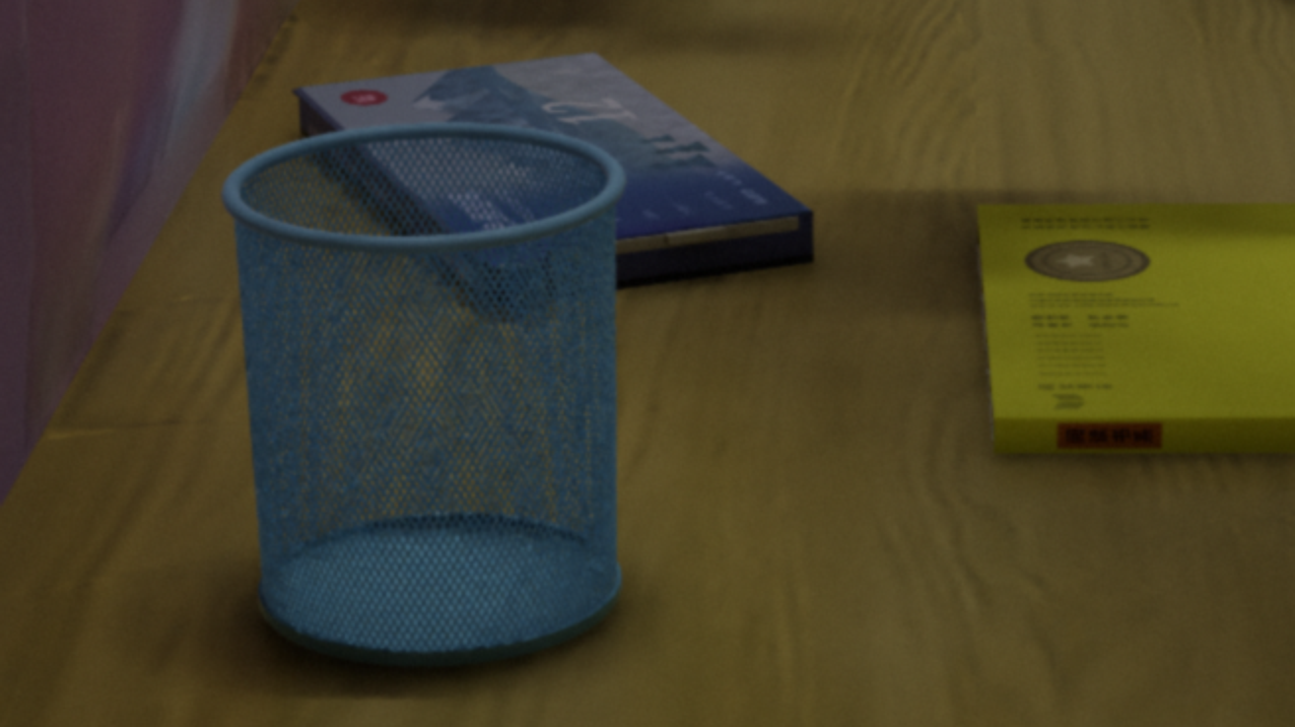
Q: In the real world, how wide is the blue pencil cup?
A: 0.082 m
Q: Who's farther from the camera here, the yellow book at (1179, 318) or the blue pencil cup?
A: the yellow book
